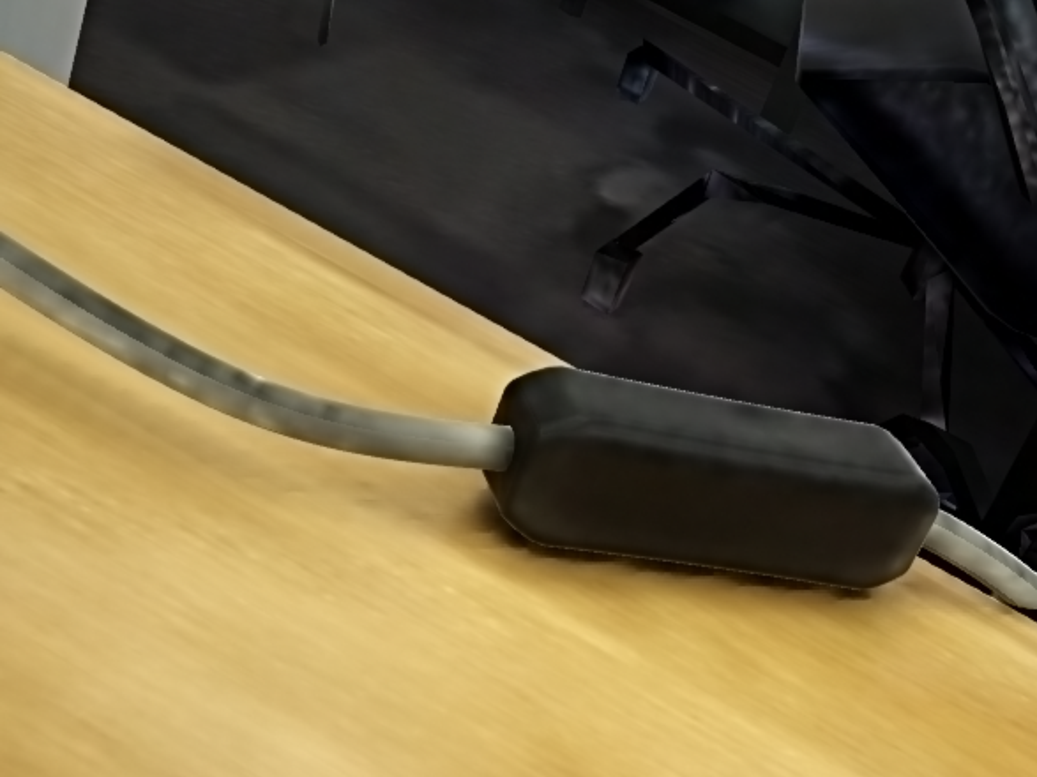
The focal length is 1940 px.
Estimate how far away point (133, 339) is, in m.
0.234
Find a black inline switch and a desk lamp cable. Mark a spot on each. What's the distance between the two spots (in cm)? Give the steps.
Black inline switch: at (726, 482), depth: about 25.3 cm
Desk lamp cable: at (45, 288), depth: about 23.3 cm
Offset in the image plane: about 8.5 cm
Depth offset = 25.3 - 23.3 = 2.0 cm
Straight-line distance = sqrt(offset in the image plane^2 + depth offset^2) = sqrt(8.5^2 + 2.0^2) = 8.7 cm
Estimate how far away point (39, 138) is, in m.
0.297
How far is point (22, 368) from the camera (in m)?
0.242
